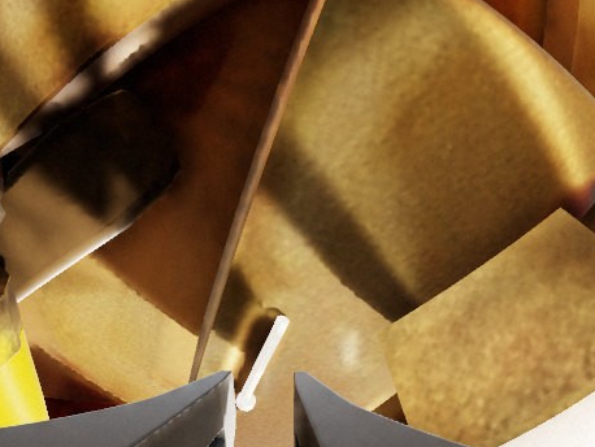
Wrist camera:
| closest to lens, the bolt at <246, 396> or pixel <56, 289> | The bolt at <246, 396>. |
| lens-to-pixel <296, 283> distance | 0.076 m. |
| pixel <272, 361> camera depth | 0.086 m. |
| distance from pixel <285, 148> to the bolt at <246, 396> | 0.063 m. |
